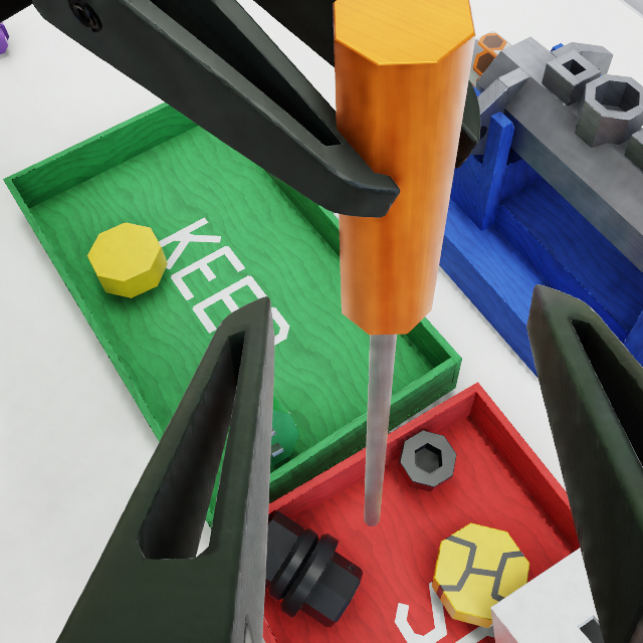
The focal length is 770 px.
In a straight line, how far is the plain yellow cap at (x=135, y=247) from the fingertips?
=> Something like 32.1 centimeters.
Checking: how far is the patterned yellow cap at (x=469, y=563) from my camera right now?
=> Estimated at 32.6 centimeters.
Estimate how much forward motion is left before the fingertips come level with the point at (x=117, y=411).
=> 18.4 centimeters.
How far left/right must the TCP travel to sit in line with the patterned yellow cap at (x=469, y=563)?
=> Looks like 5.0 centimeters to the right.
